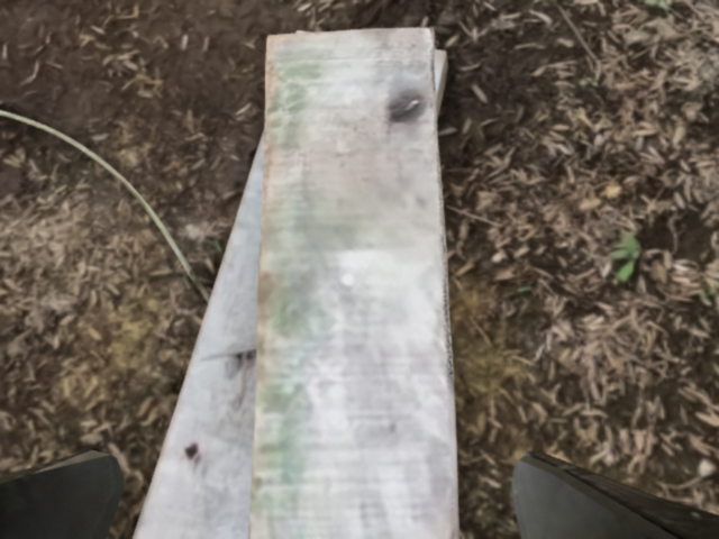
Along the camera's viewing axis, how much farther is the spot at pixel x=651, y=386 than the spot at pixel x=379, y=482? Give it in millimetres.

59

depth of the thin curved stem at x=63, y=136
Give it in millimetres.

269

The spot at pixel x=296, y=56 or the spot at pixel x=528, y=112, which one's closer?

spot at pixel x=296, y=56

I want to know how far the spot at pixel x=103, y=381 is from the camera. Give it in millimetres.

245

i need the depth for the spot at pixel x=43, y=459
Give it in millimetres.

238

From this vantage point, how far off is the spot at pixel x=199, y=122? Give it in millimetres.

276

